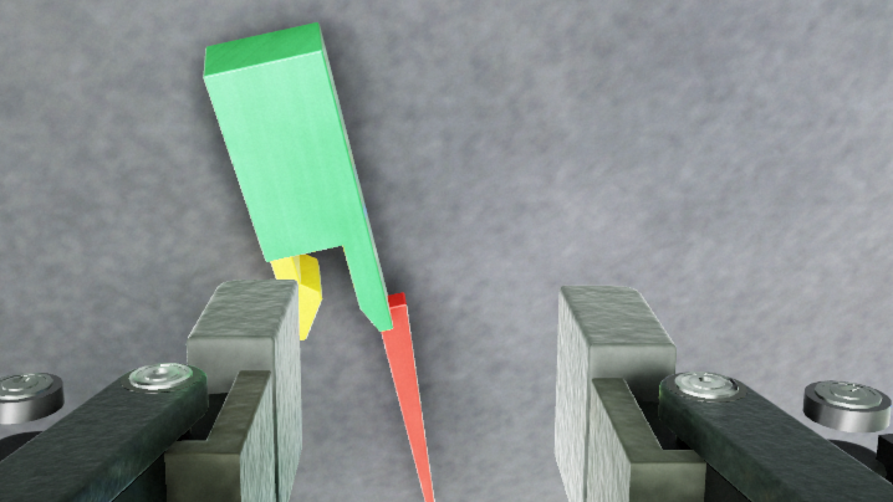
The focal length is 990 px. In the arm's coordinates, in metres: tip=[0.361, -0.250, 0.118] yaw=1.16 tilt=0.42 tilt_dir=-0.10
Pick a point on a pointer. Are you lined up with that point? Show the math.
Pointer: at (302, 178)
Where the gripper would land: (384, 164)
Error right in the image ≈ -0.011 m
Error up in the image ≈ 0.004 m
Image right, in the arm's axes = (cos(yaw), sin(yaw)) = (cos(1.16), sin(1.16)) = (0.399, 0.917)
Image up, in the arm's axes = (-sin(yaw), cos(yaw)) = (-0.917, 0.399)
Move = error right · image right + error up · image up = -0.011 · (0.399, 0.917) + 0.004 · (-0.917, 0.399) = (-0.008, -0.008) m
Target = tip + move = (0.361, -0.250) + (-0.008, -0.008) = (0.353, -0.258) m
Length of the move = √((-0.008)² + (-0.008)²) = 0.011 m
Lined up (within 0.02 m)? 0.011 < 0.02, so yes
